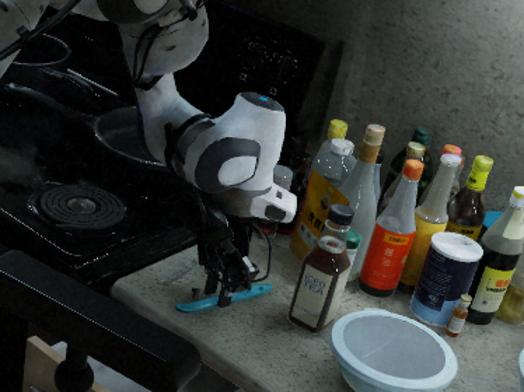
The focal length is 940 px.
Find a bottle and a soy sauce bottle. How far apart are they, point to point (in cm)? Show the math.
Bottle: at (400, 233), depth ≈ 158.1 cm
Soy sauce bottle: at (485, 289), depth ≈ 158.6 cm
Offset across the image ≈ 17.4 cm
Depth offset = 158.6 − 158.1 = 0.5 cm
Distance = √(offset across the image² + depth offset²) = √(17.4² + 0.5²) = 17.4 cm
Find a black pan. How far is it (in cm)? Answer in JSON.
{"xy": [109, 160], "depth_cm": 171.9}
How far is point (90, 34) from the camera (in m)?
2.139
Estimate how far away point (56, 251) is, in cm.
151.2
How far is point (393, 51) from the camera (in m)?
1.742
